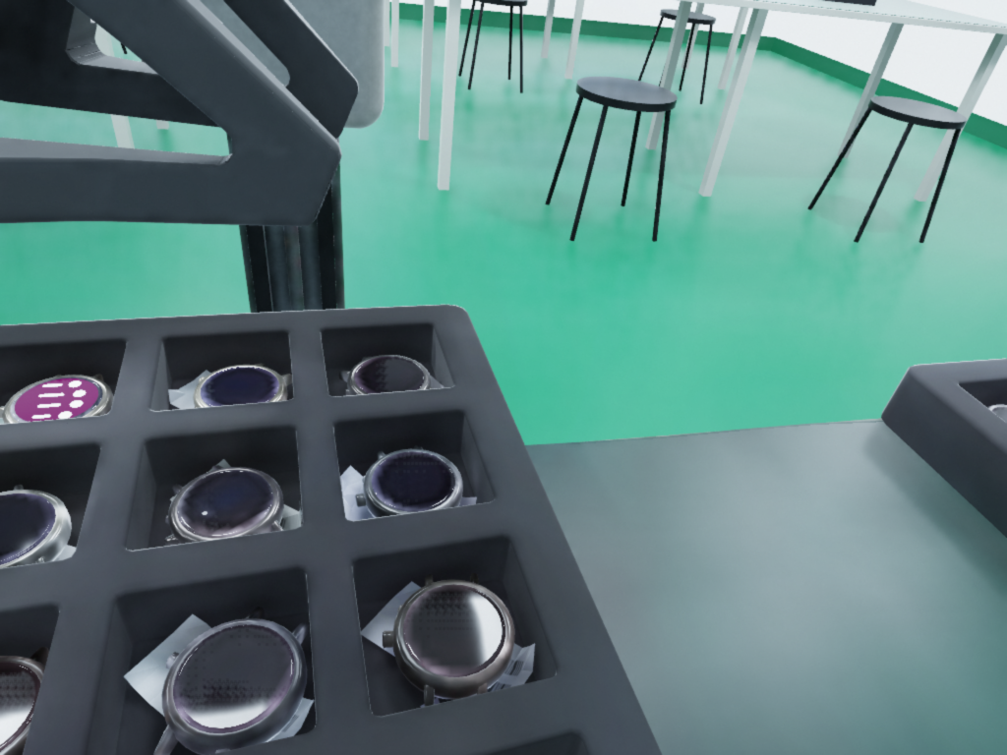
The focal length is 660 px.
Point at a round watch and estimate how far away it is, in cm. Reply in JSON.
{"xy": [255, 687], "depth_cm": 19.5}
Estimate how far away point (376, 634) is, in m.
0.227
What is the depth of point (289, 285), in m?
0.702
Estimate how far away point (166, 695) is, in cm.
19.1
